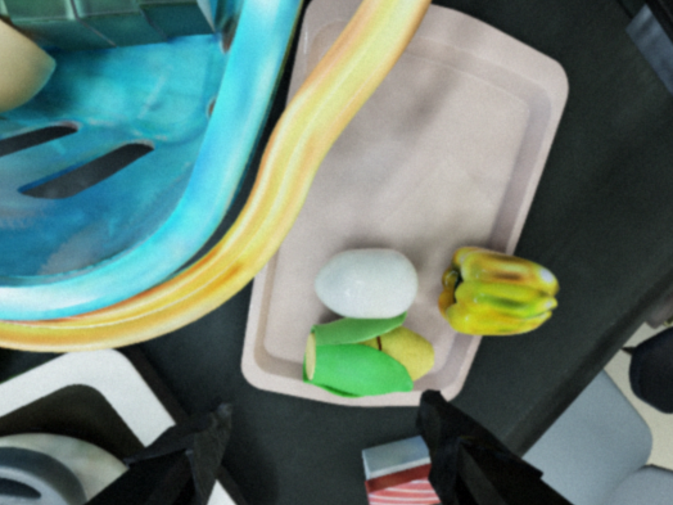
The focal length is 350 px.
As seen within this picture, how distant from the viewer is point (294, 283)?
0.691 ft

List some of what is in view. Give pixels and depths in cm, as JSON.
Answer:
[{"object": "striped block", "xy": [380, 495], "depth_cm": 22.6}, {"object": "white egg", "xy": [384, 270], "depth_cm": 18.0}]

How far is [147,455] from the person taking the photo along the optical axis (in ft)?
0.282

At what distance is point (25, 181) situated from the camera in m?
0.104

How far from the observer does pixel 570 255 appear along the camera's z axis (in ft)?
0.796

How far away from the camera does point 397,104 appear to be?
194mm

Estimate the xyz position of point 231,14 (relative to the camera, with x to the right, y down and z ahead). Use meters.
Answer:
(-0.049, -0.110, 0.166)

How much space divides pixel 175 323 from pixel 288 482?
0.775 ft

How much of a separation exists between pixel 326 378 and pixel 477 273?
0.097 metres

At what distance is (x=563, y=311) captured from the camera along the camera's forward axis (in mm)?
254

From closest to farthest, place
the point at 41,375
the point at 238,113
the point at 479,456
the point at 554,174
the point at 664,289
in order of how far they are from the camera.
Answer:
the point at 238,113
the point at 479,456
the point at 41,375
the point at 554,174
the point at 664,289

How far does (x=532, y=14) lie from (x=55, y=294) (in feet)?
0.813

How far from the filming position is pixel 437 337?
0.238 meters

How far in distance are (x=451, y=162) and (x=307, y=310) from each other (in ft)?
0.402

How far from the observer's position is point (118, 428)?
0.181m

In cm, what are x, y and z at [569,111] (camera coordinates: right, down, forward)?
(13.9, -8.4, 21.5)

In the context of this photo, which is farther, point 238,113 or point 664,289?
point 664,289

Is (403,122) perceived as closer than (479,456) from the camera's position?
No
